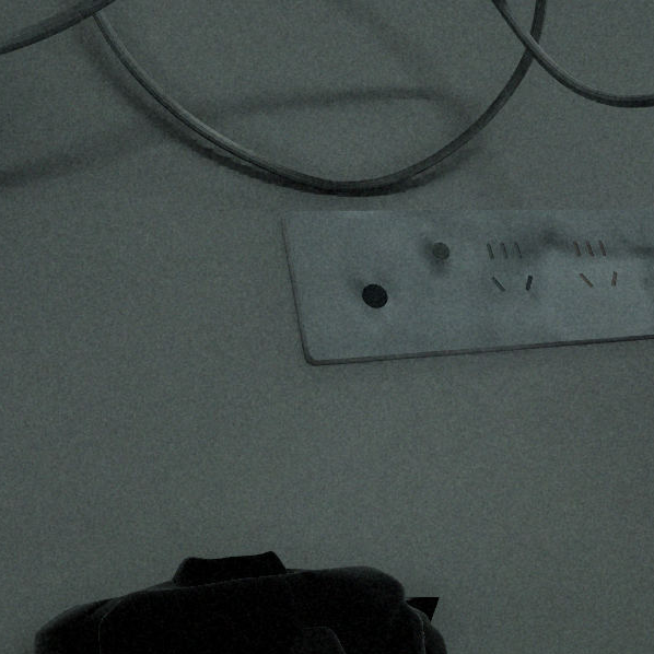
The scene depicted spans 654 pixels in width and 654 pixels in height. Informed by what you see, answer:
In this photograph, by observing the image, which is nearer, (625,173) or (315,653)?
(315,653)

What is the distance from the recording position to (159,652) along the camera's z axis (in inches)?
4.71

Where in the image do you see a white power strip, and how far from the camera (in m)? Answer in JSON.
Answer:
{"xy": [516, 281], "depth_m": 0.272}

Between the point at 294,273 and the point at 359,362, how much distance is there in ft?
0.13

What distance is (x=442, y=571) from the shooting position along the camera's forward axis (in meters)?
0.22

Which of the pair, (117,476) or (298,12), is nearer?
(117,476)

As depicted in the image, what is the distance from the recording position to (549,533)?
0.24 metres

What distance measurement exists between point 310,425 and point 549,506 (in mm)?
90

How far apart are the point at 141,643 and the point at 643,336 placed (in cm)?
23.2

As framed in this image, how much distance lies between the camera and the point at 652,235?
0.30m

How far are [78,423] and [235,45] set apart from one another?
0.540 ft

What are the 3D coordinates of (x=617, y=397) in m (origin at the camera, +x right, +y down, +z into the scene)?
(0.112, 0.027, 0.270)

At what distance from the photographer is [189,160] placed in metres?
0.26

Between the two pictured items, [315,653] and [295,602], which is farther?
[295,602]

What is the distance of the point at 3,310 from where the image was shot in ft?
0.71

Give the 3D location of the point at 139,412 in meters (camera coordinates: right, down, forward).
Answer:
(-0.058, 0.027, 0.215)

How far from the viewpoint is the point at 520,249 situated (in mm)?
279

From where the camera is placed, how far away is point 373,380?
0.796 ft
